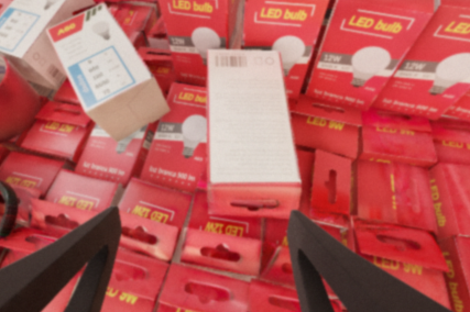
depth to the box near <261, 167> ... 169 mm
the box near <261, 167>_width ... 57 mm
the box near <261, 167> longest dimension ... 122 mm
